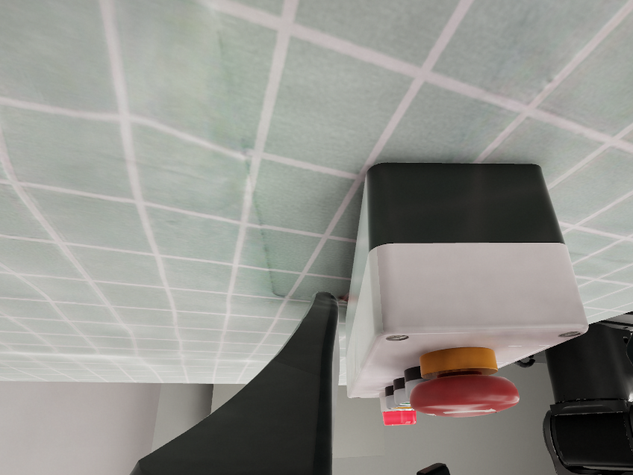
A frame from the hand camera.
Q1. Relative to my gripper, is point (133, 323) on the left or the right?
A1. left

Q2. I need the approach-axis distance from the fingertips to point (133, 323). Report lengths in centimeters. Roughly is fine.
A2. 15

